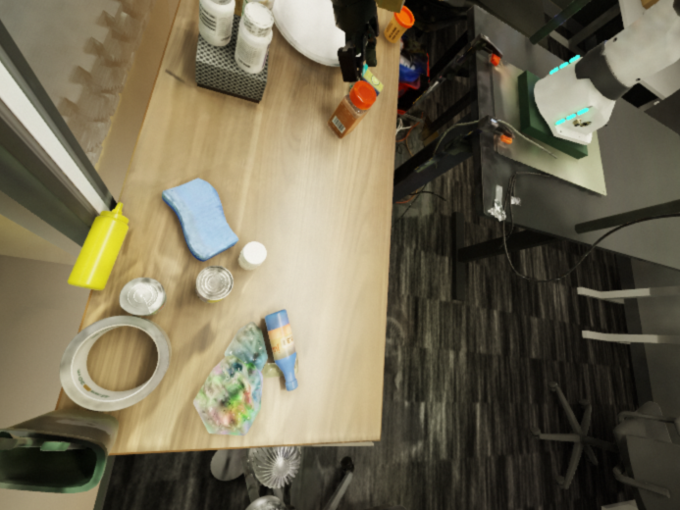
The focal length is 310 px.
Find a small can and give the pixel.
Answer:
[217, 282]

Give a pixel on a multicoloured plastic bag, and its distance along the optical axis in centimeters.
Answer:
[228, 382], 41.6 centimeters

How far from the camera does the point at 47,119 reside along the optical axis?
26.2 centimetres

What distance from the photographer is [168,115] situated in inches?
18.80

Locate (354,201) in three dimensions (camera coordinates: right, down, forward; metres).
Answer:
(0.028, -0.104, 0.595)

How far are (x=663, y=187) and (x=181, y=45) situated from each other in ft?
5.11

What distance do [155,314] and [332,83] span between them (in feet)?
1.76

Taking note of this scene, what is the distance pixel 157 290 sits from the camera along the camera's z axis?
37.2 centimetres

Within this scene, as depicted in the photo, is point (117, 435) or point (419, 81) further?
point (419, 81)

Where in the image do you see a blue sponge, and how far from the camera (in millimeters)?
[184, 201], 438 millimeters

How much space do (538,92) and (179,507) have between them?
1.87 metres

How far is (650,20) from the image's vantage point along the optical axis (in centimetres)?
59.2

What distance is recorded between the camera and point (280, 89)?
1.883ft

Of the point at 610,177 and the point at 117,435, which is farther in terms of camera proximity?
the point at 610,177

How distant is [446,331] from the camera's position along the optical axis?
1.98 m

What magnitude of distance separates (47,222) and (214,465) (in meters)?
1.31

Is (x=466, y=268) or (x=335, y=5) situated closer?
(x=335, y=5)

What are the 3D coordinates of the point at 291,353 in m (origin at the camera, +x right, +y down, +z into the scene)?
(-0.072, 0.146, 0.454)

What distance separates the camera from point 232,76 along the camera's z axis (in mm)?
485

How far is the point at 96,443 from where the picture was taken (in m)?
0.28
